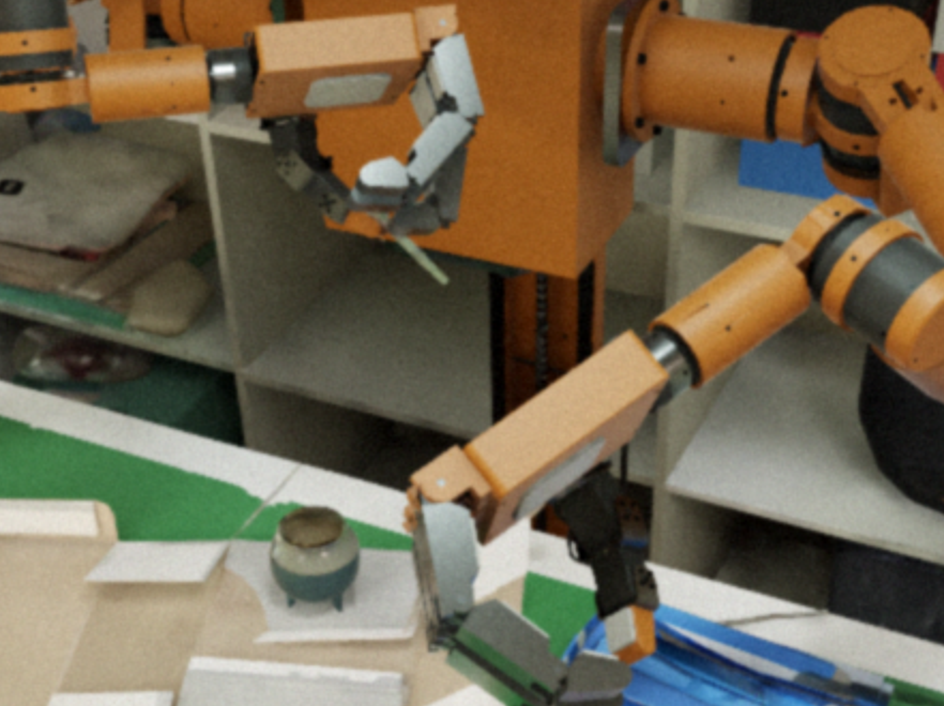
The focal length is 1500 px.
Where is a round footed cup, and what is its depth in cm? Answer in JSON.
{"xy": [324, 550], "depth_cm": 130.9}
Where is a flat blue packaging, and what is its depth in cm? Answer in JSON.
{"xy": [716, 689], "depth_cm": 112.7}
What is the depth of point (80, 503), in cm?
145.7
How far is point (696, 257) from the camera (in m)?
2.11
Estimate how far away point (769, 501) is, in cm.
222.0
